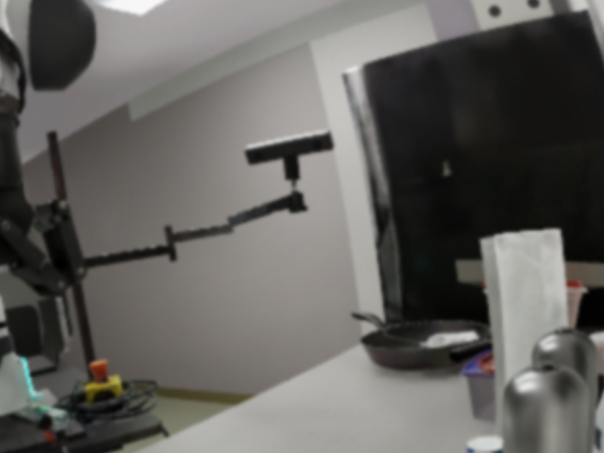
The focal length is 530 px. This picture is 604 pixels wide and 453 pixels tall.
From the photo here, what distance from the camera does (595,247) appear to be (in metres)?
1.17

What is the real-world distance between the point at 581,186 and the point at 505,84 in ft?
0.99

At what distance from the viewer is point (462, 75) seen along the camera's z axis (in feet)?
4.33

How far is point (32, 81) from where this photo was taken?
0.38 m

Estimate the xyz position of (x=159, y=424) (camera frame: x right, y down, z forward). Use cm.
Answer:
(-24.0, 33.9, 83.2)

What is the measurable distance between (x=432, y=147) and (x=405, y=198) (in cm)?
15.8

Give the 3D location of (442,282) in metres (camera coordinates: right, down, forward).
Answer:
(0.379, 0.133, 1.385)

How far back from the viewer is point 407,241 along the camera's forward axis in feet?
4.71

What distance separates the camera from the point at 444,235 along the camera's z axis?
137.7cm

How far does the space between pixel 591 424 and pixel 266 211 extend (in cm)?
88.2

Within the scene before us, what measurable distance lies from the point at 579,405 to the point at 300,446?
1.878 feet

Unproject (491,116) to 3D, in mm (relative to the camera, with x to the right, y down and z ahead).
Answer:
(489, -293, 1289)

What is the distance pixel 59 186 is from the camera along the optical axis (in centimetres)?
107.4

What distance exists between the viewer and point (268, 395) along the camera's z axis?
1037mm

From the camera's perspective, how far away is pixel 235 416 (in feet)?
3.00

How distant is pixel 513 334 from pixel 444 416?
266mm

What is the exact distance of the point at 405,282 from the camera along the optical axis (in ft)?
4.74
